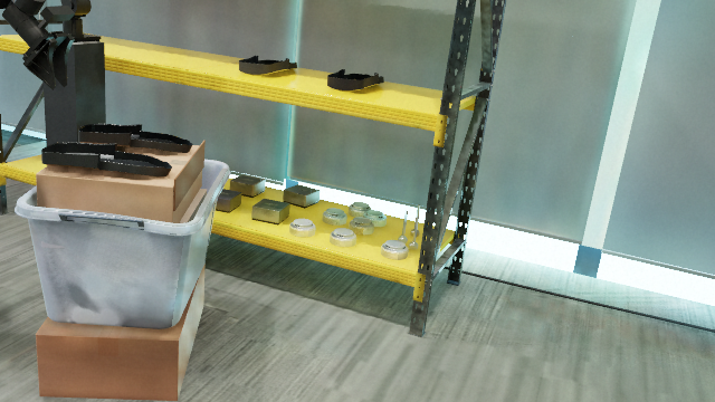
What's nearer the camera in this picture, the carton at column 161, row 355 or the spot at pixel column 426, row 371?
The carton at column 161, row 355
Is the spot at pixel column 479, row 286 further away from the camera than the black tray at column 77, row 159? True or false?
True
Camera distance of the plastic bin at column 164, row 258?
1.68 m
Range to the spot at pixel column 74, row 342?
1.73 m
